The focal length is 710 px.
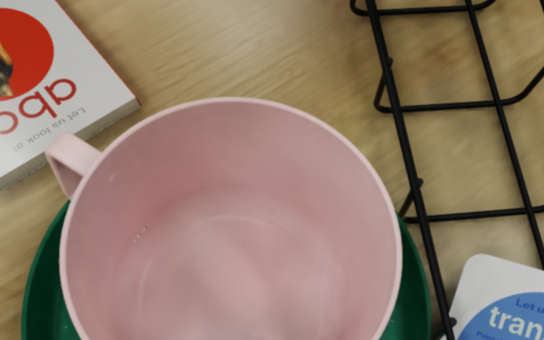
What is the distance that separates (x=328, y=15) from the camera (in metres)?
0.426

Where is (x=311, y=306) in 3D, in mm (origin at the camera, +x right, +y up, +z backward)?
(19, -65, -337)

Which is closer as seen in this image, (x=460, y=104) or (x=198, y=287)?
(x=198, y=287)

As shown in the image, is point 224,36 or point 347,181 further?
point 224,36

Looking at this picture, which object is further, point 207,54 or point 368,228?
point 207,54

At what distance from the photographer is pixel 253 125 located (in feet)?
1.003

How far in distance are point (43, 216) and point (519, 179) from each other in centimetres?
24.9

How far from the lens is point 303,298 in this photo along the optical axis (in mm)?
339

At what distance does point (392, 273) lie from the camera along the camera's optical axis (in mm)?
268

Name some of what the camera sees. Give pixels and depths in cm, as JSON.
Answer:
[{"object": "black wire rack", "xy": [411, 167], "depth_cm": 32.5}, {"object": "pink cup", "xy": [237, 224], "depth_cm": 35.3}]

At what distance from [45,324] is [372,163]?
0.604 feet

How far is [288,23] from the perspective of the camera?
1.384ft

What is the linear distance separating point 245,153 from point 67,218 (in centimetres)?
9.2

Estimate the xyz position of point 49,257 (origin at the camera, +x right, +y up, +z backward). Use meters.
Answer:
(-0.103, -0.041, -0.335)

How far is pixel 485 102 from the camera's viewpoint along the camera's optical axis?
0.403 metres

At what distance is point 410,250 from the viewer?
0.344m

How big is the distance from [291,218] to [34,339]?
130 mm

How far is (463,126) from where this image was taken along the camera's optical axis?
40.0 centimetres
